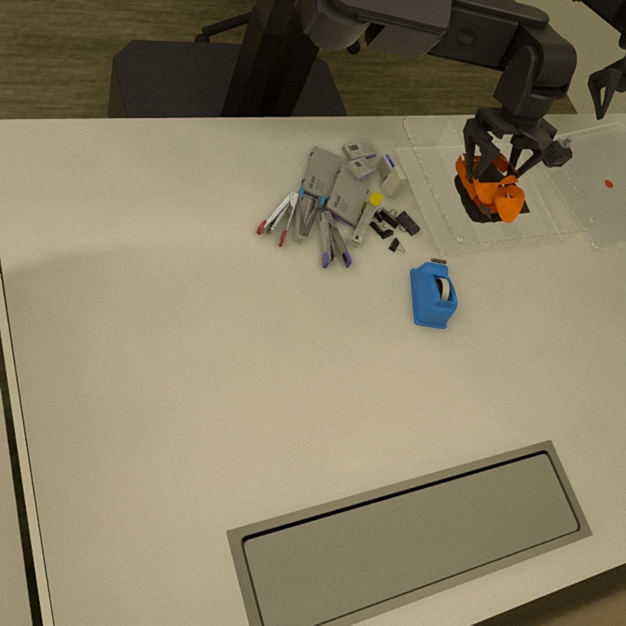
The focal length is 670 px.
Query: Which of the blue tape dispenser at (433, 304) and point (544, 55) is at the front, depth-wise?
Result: point (544, 55)
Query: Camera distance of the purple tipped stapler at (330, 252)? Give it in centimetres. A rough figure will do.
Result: 99 cm
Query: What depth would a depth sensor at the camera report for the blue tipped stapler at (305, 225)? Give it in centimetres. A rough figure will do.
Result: 100 cm
